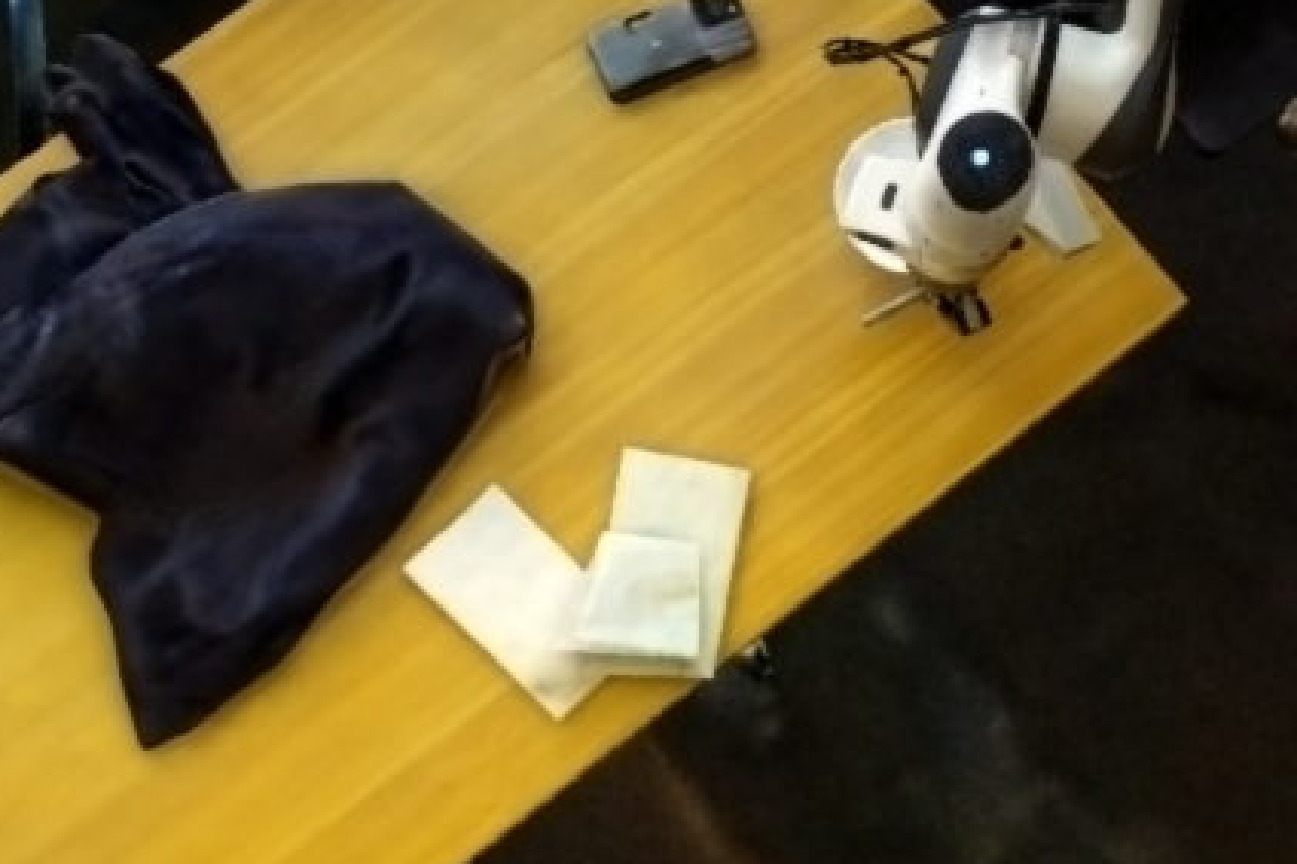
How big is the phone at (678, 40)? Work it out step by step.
True span ≈ 15.0 cm
Edge pixels: (598, 71), (747, 15)
Span in pixels = √((747 − 598)² + (71 − 15)²) = 159 px
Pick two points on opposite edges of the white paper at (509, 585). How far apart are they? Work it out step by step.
True span ≈ 19.6 cm
Edge pixels: (448, 525), (604, 680)
Span in pixels = √((604 − 448)² + (680 − 525)²) = 220 px
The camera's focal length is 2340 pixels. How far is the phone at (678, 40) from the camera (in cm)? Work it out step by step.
Distance from the camera = focal length × true span ÷ span in pixels = 2340 × 15.0 ÷ 159 = 220.8 cm
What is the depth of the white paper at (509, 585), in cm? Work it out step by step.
Distance from the camera = focal length × true span ÷ span in pixels = 2340 × 19.6 ÷ 220 = 208.5 cm
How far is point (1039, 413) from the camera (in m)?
2.115
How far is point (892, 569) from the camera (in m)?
2.846
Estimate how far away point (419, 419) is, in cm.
205.0
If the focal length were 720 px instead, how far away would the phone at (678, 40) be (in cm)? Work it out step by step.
Distance from the camera = focal length × true span ÷ span in pixels = 720 × 15.0 ÷ 159 = 67.9 cm
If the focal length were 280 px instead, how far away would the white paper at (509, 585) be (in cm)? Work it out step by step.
Distance from the camera = focal length × true span ÷ span in pixels = 280 × 19.6 ÷ 220 = 24.9 cm
